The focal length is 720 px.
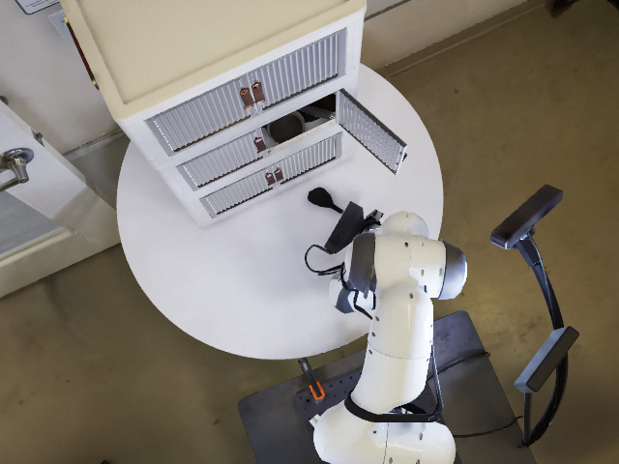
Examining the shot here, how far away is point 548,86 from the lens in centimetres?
283.7

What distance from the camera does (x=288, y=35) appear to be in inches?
48.23

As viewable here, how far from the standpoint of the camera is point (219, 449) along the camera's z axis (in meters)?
2.57

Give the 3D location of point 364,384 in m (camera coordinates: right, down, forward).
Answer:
(0.096, 0.267, 1.265)

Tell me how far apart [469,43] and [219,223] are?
1451mm

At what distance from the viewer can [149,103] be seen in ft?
3.96

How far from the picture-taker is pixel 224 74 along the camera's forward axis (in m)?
1.22

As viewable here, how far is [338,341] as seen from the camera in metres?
1.92

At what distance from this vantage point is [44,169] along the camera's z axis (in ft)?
6.30

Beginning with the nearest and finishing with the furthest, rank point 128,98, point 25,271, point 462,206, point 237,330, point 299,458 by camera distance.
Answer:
point 128,98
point 299,458
point 237,330
point 25,271
point 462,206

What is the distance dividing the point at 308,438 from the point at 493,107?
1.66 meters

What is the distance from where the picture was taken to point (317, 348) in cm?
192.1

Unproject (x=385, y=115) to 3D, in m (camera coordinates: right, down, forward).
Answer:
(0.217, -0.333, 2.060)

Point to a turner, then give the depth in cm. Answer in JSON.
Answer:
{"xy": [313, 197], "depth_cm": 199.5}

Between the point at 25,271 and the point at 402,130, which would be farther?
the point at 25,271

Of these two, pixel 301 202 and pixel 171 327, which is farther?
pixel 171 327

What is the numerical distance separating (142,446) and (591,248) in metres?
1.79

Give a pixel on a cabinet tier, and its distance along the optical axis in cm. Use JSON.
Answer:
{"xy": [224, 158], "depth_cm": 160.3}

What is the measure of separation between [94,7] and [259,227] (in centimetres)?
86.6
